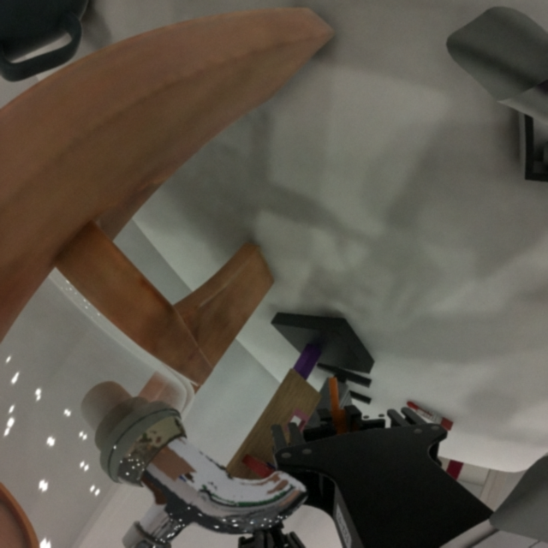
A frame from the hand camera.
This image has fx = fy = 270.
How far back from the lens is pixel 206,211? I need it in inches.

I'd estimate 7.8 inches.

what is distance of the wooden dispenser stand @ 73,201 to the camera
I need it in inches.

Depth: 1.3 inches.

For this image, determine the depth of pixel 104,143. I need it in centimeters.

The camera is 2.9 centimeters from pixel 104,143.

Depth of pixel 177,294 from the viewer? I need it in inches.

I'd say 15.2 inches.

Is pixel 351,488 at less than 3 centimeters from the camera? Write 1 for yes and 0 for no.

0

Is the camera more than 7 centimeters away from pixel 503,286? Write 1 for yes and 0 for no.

1

